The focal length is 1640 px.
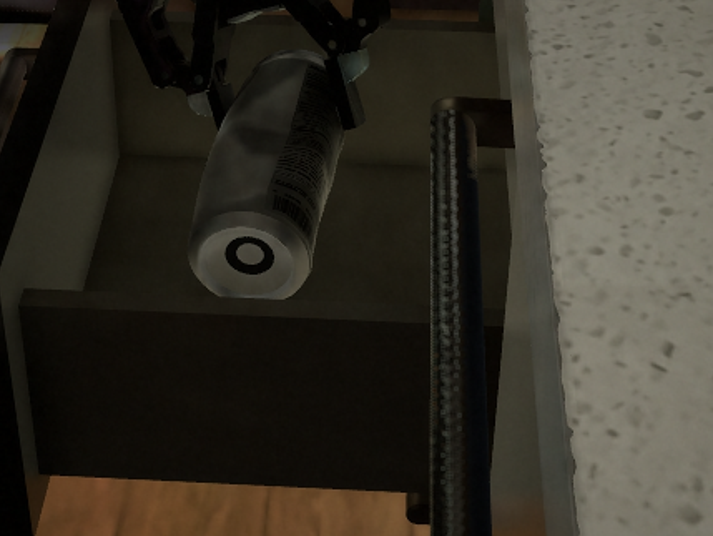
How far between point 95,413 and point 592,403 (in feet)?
1.470

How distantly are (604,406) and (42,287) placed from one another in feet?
1.558

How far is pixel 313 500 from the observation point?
5.146ft

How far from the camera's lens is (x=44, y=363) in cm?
72.2

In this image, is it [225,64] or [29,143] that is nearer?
[29,143]

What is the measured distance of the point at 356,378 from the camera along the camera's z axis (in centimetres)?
72.0

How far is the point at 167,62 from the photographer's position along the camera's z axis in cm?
84.4

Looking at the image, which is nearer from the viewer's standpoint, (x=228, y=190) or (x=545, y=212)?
(x=545, y=212)

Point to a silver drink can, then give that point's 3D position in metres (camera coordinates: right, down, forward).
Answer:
(258, 182), at (-0.045, -0.039, 0.753)

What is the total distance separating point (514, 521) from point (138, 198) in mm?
402

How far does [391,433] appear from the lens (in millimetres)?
739

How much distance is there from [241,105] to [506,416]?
253mm

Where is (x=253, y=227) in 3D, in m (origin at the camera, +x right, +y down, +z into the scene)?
(-0.046, -0.018, 0.732)

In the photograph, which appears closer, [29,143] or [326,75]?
[29,143]

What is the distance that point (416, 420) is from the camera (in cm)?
73.4

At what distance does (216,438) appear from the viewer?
0.745m

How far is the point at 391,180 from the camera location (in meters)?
0.943

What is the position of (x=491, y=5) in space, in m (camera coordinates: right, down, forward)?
(0.076, -0.149, 0.934)
